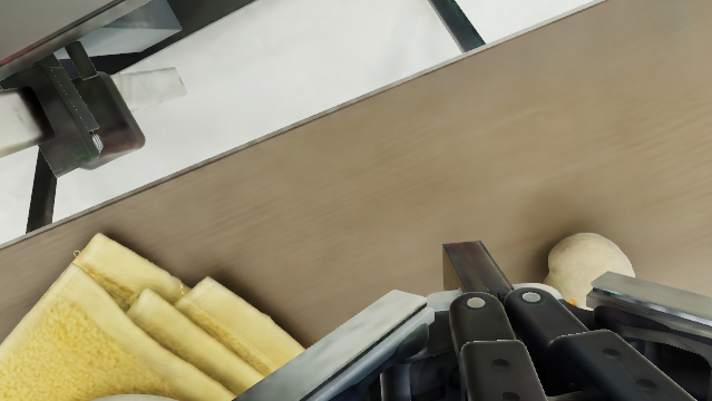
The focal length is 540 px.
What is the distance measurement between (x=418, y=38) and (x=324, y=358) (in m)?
0.85

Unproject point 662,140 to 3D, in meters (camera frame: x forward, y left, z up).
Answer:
(0.224, -0.129, 0.025)

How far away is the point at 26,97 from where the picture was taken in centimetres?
17.6

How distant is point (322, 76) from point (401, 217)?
2.318ft

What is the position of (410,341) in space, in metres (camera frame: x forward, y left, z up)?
(0.110, -0.011, -0.029)

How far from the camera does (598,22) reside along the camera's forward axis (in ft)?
0.69

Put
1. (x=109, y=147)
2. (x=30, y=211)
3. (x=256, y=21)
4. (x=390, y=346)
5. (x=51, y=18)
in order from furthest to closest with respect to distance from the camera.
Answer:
(x=256, y=21), (x=30, y=211), (x=109, y=147), (x=51, y=18), (x=390, y=346)

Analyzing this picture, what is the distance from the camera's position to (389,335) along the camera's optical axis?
0.357ft

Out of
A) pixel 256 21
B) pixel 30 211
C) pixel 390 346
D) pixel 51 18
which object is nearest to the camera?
pixel 390 346

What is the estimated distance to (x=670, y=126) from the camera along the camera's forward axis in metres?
0.22

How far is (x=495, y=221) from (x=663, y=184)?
7.5cm

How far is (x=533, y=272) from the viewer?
0.786 ft

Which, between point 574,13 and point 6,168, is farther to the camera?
point 6,168

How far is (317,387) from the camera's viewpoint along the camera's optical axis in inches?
3.60

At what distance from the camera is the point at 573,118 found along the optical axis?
220 mm

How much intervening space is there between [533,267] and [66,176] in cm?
90.4

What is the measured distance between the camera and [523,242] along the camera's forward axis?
0.771 ft

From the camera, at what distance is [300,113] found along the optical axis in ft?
3.00

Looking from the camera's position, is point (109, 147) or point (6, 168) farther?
point (6, 168)

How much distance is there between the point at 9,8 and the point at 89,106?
6.4 cm

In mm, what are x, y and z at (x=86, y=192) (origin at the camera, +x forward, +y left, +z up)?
(939, 469, 14)

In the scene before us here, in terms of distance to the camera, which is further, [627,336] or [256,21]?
[256,21]

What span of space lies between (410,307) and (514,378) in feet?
0.10
